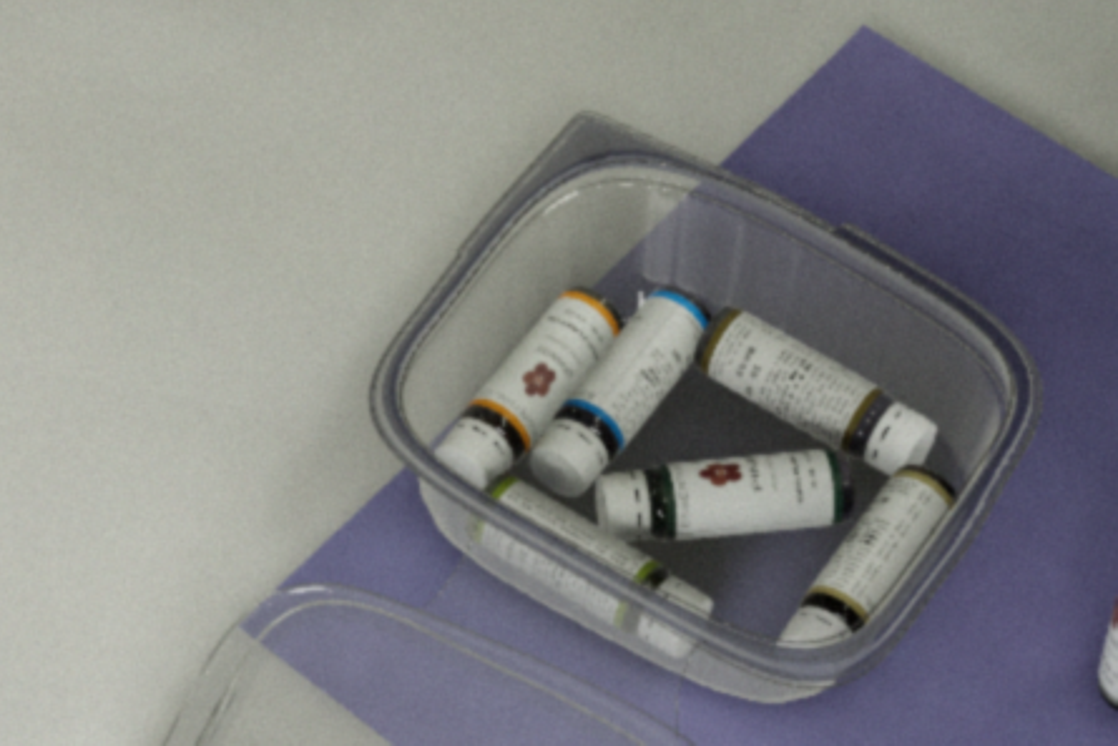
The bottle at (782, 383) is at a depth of 1.5 m.
